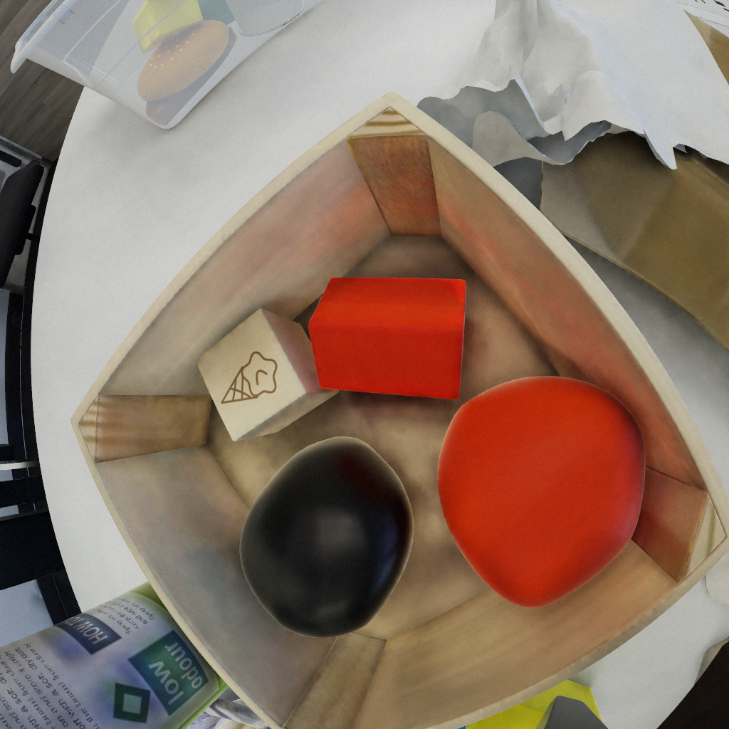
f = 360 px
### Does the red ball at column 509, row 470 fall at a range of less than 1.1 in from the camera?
nope

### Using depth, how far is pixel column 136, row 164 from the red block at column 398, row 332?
The distance is about 8.5 in.

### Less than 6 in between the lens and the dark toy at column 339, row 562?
yep

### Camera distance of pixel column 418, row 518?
I'd say 4.6 in.

